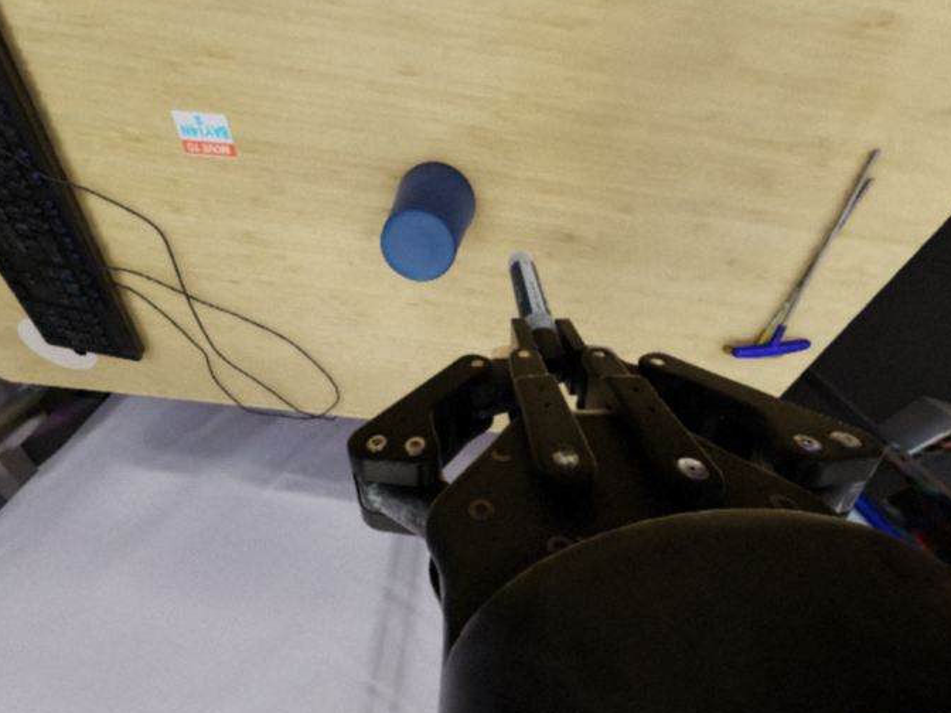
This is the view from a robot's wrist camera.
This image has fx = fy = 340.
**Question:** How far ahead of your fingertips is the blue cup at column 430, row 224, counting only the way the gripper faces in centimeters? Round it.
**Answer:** Approx. 10 centimetres.

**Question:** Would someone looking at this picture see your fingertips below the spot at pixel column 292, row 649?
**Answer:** No.

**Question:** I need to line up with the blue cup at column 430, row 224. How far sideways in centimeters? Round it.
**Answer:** 7 centimetres to the left.

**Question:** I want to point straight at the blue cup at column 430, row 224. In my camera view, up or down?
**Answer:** Up.

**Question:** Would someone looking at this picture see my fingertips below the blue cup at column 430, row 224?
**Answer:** Yes.

